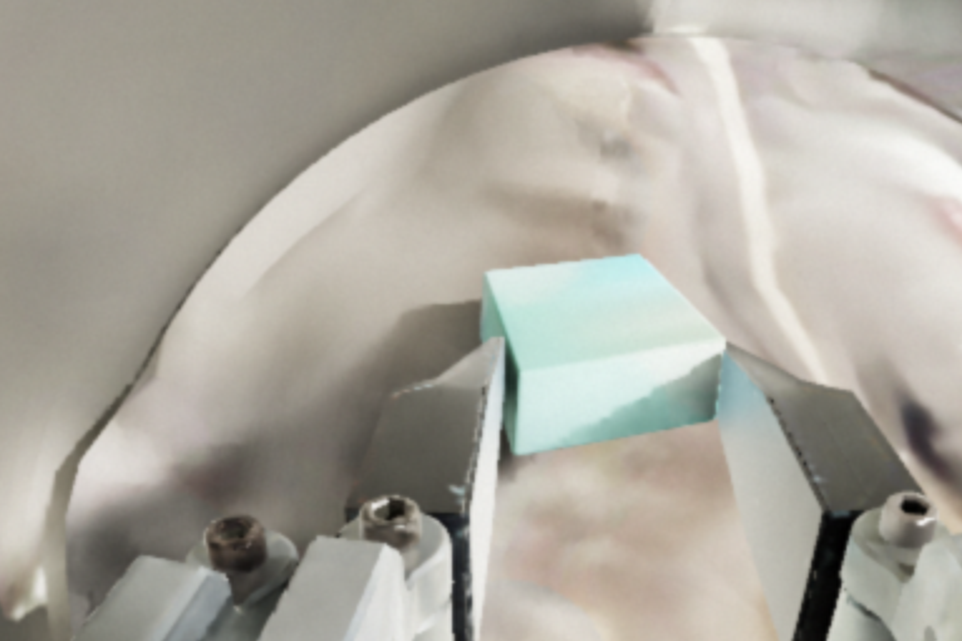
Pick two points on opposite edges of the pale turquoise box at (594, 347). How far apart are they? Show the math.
Actual size ≈ 3.2 cm
Edges: (505, 363), (713, 327)
Size in pixels = √((713 − 505)² + (363 − 327)²) = 211 px
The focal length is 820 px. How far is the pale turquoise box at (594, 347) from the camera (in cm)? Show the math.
Distance = focal length × actual size ÷ size in pixels = 820 × 3.2 ÷ 211 = 12.4 cm
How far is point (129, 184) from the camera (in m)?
0.171
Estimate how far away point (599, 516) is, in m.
0.153
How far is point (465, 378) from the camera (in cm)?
10.4
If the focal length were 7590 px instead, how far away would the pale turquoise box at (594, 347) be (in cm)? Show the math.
Distance = focal length × actual size ÷ size in pixels = 7590 × 3.2 ÷ 211 = 115.1 cm
